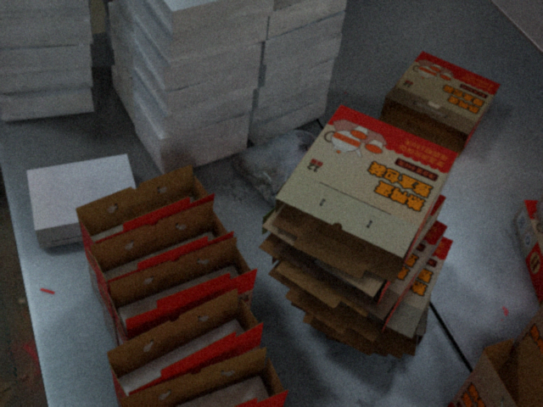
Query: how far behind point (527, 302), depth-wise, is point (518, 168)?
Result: ~31 centimeters
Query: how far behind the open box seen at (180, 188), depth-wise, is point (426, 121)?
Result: ~59 centimeters
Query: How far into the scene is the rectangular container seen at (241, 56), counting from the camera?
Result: ~170 centimeters
